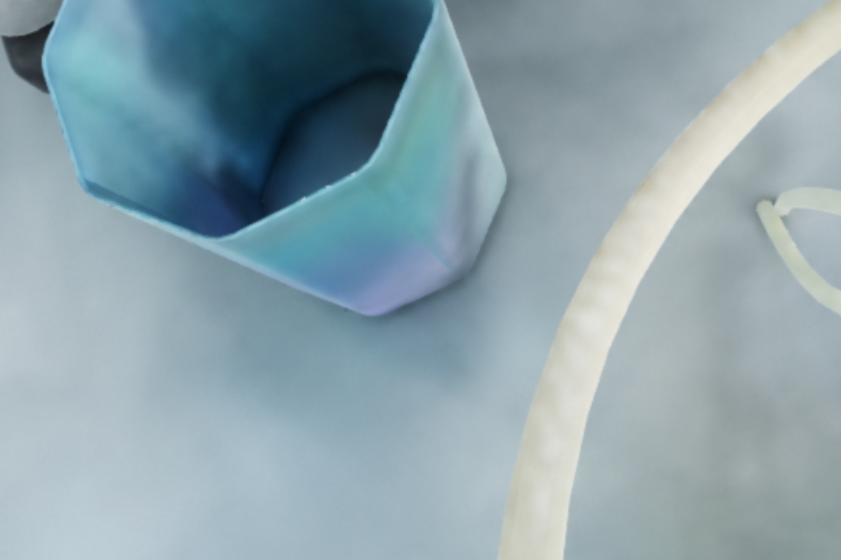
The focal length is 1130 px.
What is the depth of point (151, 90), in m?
0.746
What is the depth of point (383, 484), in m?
0.840
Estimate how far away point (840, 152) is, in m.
0.763
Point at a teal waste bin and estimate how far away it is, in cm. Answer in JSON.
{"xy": [278, 22], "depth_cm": 79.5}
